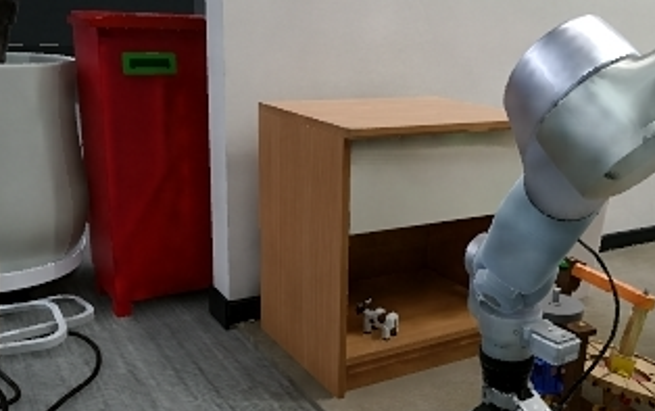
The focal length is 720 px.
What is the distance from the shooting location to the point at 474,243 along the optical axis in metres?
0.847

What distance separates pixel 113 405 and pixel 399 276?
2.057ft

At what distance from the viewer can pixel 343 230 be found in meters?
1.086

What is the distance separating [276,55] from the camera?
136.1cm

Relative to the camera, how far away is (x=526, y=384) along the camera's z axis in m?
0.840

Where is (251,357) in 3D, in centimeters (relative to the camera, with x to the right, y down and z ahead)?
(-13.6, 28.3, 133.3)

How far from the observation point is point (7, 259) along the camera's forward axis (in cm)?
144.7

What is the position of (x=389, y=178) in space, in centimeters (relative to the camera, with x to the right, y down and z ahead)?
(9.9, -4.0, 110.4)

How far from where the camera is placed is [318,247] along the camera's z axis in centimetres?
116.2

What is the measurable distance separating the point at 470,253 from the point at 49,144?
95.7 cm

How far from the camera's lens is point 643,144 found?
0.437 metres

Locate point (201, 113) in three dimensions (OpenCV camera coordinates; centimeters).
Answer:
(-24.9, -18.4, 149.2)

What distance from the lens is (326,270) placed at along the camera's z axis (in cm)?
114.4

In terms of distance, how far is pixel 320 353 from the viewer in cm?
119.9
